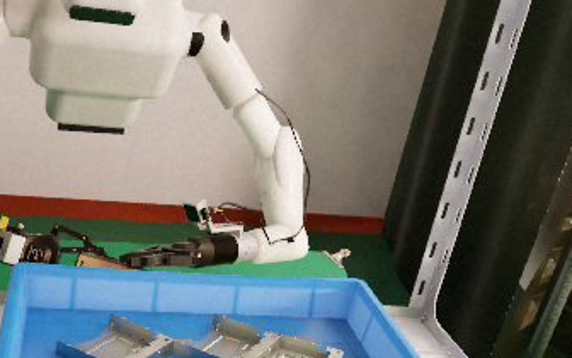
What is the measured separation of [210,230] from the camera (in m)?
1.577

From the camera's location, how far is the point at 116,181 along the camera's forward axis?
10.871ft

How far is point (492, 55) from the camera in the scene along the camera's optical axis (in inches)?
47.98

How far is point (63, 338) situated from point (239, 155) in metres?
2.254

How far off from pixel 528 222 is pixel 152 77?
1.253 metres

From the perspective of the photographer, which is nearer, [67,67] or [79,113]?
[67,67]

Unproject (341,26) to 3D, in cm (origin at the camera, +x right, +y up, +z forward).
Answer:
(22.1, 60.9, 319.4)

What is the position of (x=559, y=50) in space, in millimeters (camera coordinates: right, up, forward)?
(794, 374, 2317)

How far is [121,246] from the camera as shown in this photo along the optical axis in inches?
75.19

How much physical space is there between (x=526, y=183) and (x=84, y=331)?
5.298ft

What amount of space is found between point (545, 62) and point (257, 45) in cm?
118.1

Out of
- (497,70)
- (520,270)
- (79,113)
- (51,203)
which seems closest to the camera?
(497,70)

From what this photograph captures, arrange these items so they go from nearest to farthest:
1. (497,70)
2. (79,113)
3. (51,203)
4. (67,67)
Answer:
(497,70), (67,67), (79,113), (51,203)

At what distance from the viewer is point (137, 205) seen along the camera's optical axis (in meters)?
3.374

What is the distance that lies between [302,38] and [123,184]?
949 mm

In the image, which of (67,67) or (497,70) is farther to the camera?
(67,67)

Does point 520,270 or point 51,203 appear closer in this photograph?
point 520,270

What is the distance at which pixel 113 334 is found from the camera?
1174 millimetres

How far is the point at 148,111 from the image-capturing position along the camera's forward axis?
319.7 cm

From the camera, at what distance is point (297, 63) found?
3232 mm

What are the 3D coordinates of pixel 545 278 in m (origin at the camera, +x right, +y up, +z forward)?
(0.783, -0.300, 2.418)

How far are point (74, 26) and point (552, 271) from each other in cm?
156.2

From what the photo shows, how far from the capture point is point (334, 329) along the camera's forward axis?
1.305m
